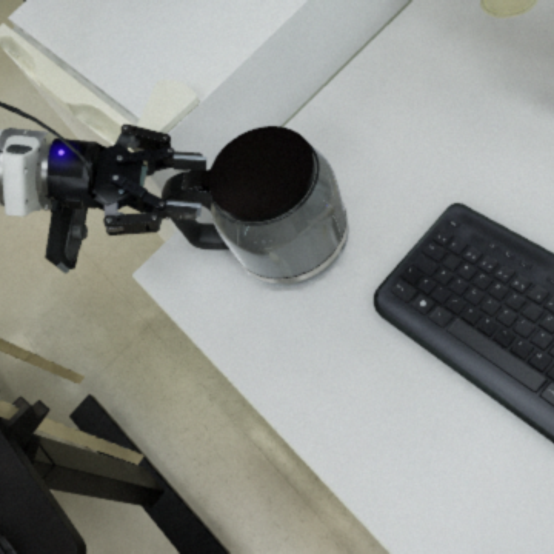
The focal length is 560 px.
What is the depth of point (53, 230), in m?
0.67
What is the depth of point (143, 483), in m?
1.24
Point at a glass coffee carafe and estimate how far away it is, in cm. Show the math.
Pixel: (279, 242)
Edge pixels: (223, 147), (306, 283)
Apparent span = √((306 − 223)² + (283 − 147)²) = 159 px
Actual span ≈ 18.7 cm
Distance = focal length × actual span ÷ apparent span = 560 × 18.7 ÷ 159 = 65.9 cm
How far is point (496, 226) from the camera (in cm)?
62.2
